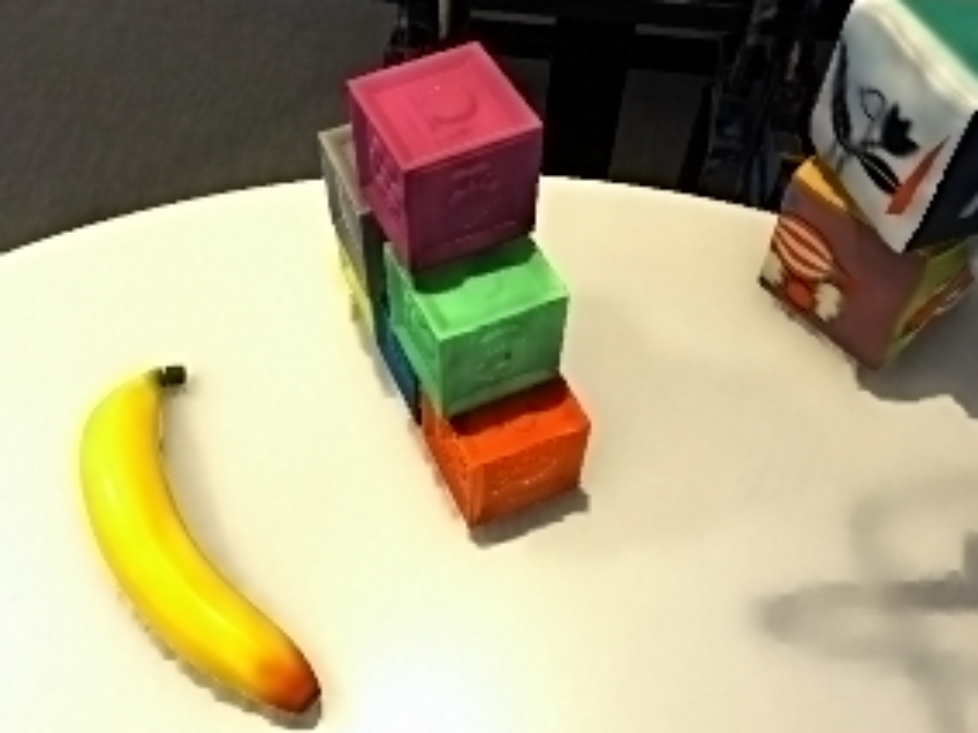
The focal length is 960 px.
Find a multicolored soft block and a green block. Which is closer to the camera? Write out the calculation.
Multicolored soft block: pixel (886, 305), depth ≈ 43.3 cm
Green block: pixel (461, 347), depth ≈ 36.4 cm
Depths: 36.4 < 43.3
Answer: green block
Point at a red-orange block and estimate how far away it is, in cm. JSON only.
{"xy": [520, 444], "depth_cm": 38.6}
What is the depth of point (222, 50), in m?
1.844
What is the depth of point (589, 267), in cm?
50.9
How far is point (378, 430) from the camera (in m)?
0.455
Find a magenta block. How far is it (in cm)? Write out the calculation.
Position in the image: (475, 171)
Endpoints: (418, 58), (482, 252)
Apparent size = √((482 − 418)² + (252 − 58)²) = 204 px
True size ≈ 7.6 cm
Depth = focal length × true size ÷ apparent size = 960 × 7.6 ÷ 204 = 35.8 cm
